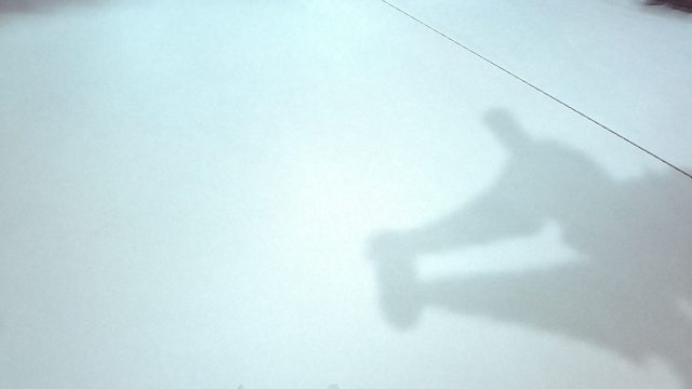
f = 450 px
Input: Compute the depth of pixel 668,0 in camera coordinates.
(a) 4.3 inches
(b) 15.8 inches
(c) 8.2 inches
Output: b
